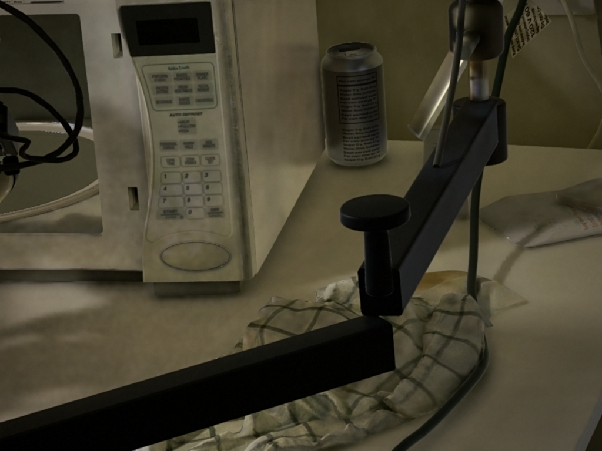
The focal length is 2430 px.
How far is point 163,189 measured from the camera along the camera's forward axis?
2.243 m

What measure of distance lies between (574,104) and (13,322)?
705 millimetres

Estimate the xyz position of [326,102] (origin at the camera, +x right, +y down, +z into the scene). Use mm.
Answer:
(27, -131, 2584)

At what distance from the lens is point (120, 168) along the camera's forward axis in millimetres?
2283

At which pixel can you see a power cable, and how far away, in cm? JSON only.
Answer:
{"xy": [427, 428], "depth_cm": 194.3}

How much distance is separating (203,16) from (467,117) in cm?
82.1

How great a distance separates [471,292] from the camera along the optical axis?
7.211ft

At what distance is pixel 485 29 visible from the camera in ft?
4.562

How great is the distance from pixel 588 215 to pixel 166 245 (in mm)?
433

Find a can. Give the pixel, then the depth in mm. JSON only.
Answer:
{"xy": [343, 108], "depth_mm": 2570}

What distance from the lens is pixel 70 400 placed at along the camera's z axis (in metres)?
2.084

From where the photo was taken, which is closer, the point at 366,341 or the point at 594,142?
the point at 366,341

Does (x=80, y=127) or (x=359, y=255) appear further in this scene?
(x=359, y=255)

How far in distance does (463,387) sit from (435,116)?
1.216 ft

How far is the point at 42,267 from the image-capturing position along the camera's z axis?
91.97 inches

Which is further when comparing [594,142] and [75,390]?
[594,142]

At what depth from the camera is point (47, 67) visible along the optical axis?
2634 mm

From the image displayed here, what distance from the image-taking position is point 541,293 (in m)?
2.229

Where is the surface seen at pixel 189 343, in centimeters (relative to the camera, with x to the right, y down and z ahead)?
(-10.0, 10.6, 218.2)
